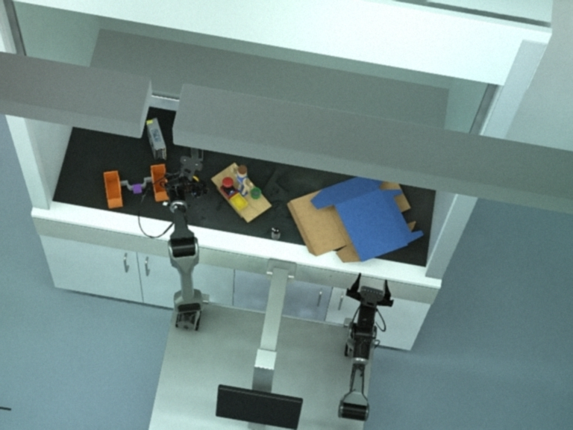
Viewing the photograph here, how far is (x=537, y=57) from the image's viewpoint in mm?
3067

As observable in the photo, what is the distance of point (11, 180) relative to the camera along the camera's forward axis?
5.34 metres

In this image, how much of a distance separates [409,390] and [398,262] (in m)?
0.84

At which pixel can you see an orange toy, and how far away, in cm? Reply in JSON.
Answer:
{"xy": [157, 169], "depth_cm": 446.8}

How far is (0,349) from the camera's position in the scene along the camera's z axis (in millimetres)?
5020

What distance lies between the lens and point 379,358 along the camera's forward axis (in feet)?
16.71

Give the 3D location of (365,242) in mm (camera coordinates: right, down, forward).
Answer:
(274, 95, 4353)

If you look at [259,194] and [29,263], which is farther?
[29,263]

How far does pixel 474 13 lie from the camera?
3.01 meters

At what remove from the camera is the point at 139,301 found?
5.04 m

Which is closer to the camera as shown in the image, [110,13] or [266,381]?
[110,13]

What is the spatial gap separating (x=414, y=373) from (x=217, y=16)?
92.44 inches

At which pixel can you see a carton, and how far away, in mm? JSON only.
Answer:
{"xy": [327, 216], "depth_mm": 4461}

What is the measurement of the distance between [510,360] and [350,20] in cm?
244.1

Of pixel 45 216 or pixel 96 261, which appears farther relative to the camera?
pixel 96 261

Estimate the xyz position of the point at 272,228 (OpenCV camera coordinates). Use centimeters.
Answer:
(-4.8, 4.8, 437.8)

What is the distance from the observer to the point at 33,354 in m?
5.02

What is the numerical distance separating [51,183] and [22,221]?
0.94 meters

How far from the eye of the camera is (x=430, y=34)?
3.06 metres

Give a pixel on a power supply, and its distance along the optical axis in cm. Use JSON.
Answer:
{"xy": [152, 129], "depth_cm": 446.4}
